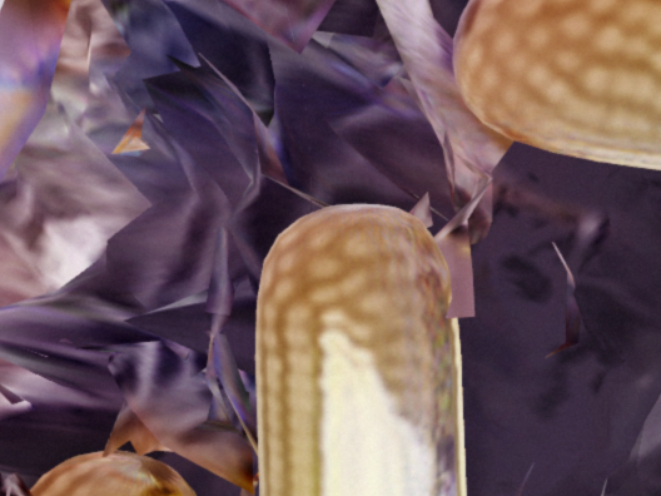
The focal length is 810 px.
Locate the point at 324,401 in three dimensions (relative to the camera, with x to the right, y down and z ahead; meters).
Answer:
(-0.001, 0.035, 0.182)

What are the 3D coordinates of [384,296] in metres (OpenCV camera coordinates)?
(0.012, 0.011, 0.180)

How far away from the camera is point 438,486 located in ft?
0.63

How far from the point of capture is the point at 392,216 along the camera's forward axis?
19.0cm

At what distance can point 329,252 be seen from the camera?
0.599ft

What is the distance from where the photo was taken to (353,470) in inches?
7.27

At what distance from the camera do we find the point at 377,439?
0.18m

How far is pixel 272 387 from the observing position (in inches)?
7.46

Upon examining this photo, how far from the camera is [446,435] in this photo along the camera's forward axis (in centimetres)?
19.2

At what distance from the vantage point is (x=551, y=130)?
0.20 metres

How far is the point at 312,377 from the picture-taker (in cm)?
18.2

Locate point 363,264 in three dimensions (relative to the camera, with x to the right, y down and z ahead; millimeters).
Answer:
(8, 4, 181)

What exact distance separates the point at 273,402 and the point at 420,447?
0.04 meters
